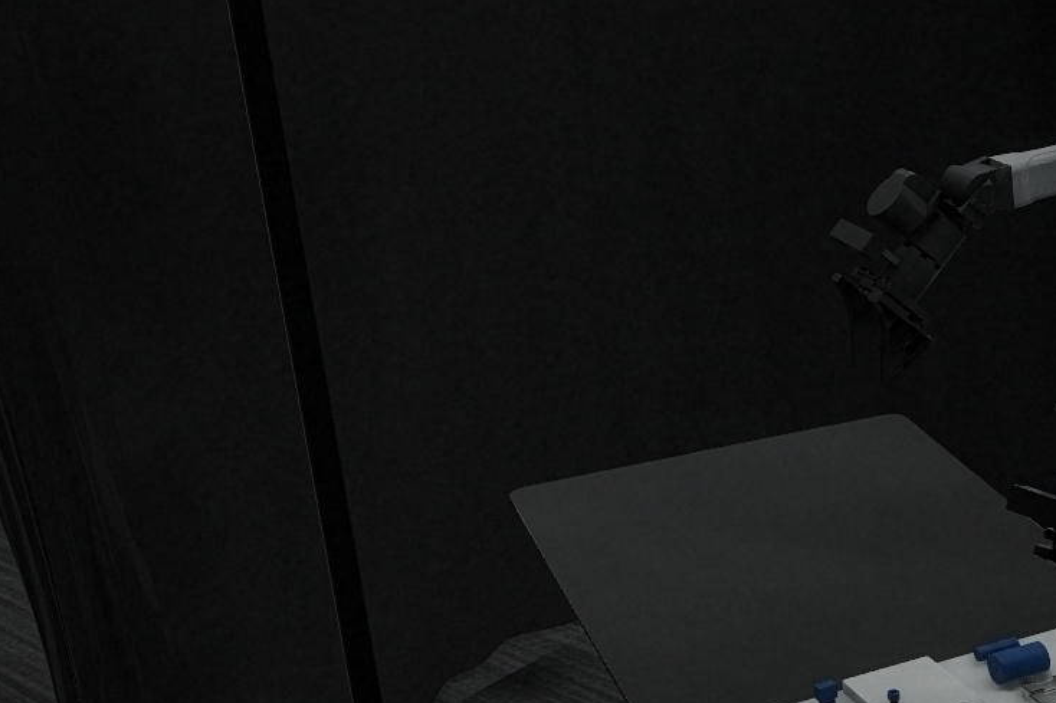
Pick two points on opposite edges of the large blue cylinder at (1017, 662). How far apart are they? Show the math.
True span ≈ 6.5 cm
Edges: (988, 671), (1048, 654)
Apparent span = sqrt((1048 - 988)^2 + (671 - 654)^2) = 62 px
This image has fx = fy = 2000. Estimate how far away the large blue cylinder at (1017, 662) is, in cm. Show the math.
Depth = focal length * true span / apparent span = 2000 * 6.5 / 62 = 209.7 cm
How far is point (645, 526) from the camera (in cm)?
268.8
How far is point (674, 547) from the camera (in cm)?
261.7
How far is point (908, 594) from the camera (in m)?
2.400
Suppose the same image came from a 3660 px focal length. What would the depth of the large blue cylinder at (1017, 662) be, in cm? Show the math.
Depth = focal length * true span / apparent span = 3660 * 6.5 / 62 = 383.7 cm
